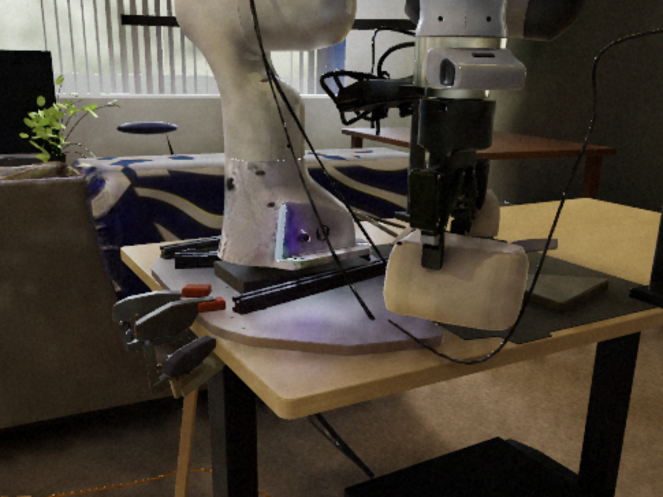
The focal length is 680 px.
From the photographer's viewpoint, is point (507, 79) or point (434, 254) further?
point (434, 254)

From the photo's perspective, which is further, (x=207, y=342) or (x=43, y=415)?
(x=43, y=415)

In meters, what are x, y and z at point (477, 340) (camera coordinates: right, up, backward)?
(0.177, -0.112, -0.821)

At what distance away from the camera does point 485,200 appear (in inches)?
30.26

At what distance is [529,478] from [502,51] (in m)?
1.125

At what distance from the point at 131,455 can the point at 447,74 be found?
162.9 cm

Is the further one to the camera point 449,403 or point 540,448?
point 449,403

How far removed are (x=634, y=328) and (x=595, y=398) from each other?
675mm

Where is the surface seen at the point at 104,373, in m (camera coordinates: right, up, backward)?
(-0.626, -0.346, -1.873)

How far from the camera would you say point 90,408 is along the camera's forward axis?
1.897 m

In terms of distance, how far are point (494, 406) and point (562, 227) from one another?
983mm

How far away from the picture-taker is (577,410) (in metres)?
2.228

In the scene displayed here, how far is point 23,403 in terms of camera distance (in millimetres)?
1801

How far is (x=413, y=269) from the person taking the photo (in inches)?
28.37

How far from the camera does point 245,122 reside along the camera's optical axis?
2.934 feet

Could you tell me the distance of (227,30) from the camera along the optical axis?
0.883 m

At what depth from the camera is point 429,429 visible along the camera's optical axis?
208.7 cm
